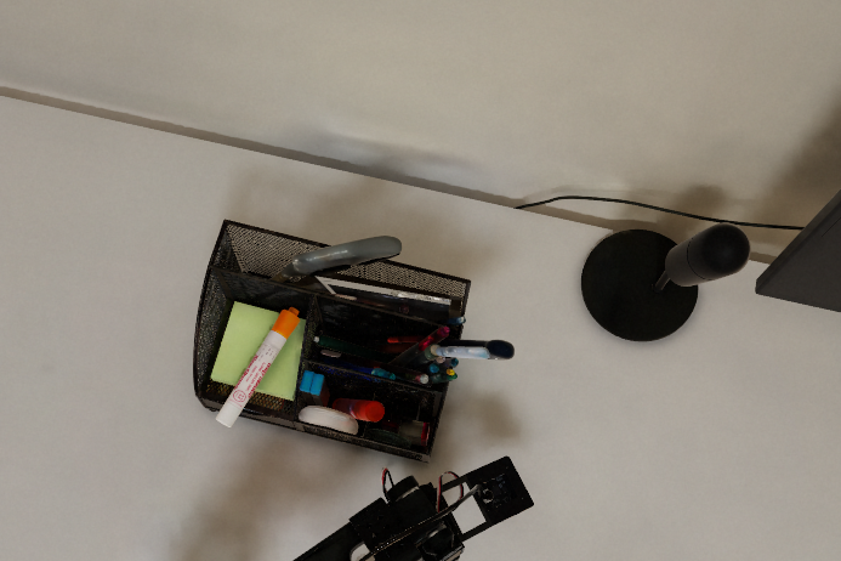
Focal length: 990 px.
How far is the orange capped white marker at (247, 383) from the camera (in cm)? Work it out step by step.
Physical span ≈ 9.2 cm
Edges: (222, 423), (279, 334)
Span in pixels = √((279 - 222)² + (423 - 334)²) = 106 px
Depth = focal length · physical span / span in pixels = 990 · 9.2 / 106 = 85.9 cm
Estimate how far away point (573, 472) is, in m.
0.934
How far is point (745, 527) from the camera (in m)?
0.930
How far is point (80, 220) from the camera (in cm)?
97.0
